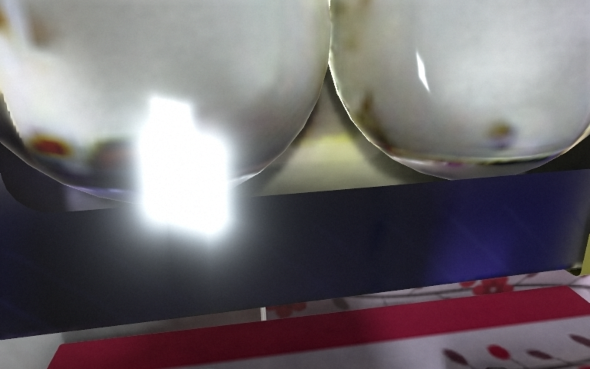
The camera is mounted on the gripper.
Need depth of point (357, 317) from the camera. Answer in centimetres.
~13.9cm.

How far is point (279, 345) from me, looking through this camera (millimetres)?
~128mm.

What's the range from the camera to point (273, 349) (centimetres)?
~12.6cm.

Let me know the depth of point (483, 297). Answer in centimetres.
~14.6cm.

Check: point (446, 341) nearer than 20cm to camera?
Yes.

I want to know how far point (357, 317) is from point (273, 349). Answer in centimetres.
~3.0cm.

